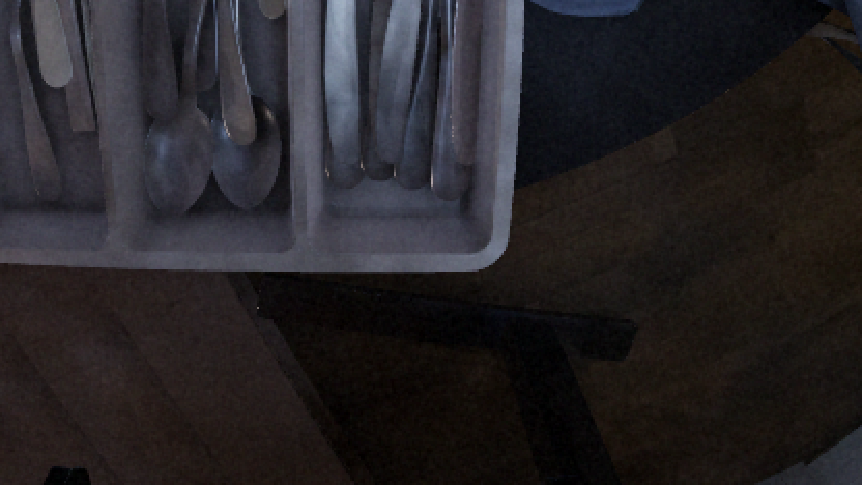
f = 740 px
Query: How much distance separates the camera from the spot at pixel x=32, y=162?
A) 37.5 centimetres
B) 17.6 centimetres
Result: A
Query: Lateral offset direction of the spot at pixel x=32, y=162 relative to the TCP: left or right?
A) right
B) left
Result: B
